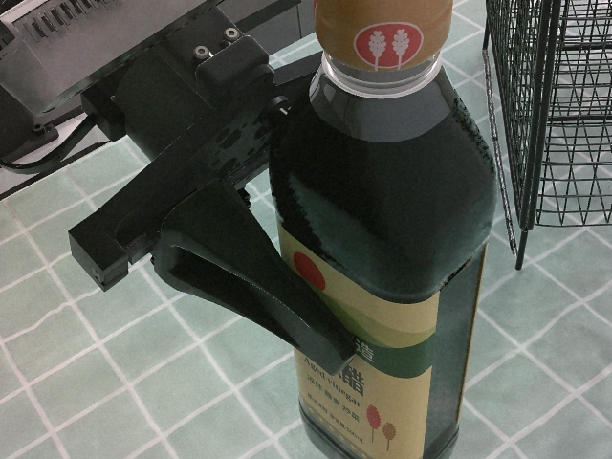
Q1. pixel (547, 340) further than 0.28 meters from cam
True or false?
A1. True

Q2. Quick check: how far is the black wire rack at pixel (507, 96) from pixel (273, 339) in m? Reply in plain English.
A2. It comes to 0.215 meters.

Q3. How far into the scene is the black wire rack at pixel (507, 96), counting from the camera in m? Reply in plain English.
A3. I'd estimate 0.550 meters.

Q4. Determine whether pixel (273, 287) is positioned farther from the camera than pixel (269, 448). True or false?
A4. False

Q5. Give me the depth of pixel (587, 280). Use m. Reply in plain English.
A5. About 0.508 meters.

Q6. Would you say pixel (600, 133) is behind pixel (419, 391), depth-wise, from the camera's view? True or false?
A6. True

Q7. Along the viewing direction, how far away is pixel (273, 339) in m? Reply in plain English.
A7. About 0.503 meters.

